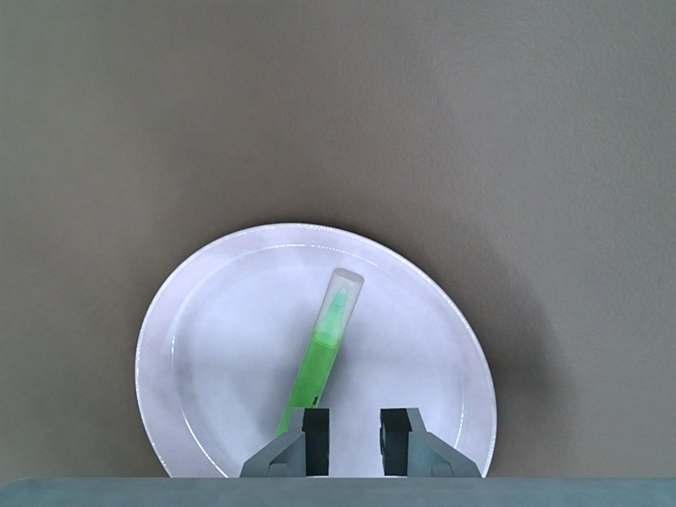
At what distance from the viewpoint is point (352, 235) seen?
0.571ft

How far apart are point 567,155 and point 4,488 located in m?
0.22

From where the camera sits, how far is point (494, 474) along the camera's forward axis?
0.680 feet

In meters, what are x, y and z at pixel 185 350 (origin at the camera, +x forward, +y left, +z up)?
(0.226, 0.086, -0.055)

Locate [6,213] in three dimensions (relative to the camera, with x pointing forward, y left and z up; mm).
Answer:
(239, 198, 24)

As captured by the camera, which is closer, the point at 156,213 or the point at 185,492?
the point at 185,492

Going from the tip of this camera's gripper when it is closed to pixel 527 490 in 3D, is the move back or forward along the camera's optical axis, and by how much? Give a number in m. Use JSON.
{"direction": "back", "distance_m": 0.058}

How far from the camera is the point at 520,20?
6.51 inches

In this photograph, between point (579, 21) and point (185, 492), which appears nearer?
point (185, 492)

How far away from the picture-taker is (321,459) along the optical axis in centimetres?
14.0

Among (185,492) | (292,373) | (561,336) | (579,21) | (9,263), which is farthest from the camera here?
(9,263)

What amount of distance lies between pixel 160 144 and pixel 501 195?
172mm

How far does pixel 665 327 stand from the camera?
0.580 feet

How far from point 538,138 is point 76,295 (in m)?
0.26

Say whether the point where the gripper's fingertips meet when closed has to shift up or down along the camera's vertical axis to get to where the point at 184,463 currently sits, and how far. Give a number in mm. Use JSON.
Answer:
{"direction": "down", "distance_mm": 53}

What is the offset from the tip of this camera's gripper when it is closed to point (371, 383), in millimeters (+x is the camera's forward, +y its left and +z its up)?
(48, -11, -1)

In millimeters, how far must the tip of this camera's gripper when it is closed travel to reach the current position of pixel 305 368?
45

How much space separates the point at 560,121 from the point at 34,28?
0.27m

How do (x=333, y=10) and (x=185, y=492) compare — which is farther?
(x=333, y=10)

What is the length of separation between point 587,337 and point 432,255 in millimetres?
80

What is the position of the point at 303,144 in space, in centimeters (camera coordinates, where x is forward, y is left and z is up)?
(19.4, 1.7, 5.3)

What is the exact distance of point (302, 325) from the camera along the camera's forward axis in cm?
20.8

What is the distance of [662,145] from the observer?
0.537 ft

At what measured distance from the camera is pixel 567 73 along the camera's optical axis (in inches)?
6.52

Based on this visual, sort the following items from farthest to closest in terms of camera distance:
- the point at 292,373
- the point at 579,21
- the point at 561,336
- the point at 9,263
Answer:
the point at 9,263 > the point at 292,373 > the point at 561,336 > the point at 579,21

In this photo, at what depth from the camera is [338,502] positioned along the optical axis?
9.7 cm

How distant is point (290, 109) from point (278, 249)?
0.07 m
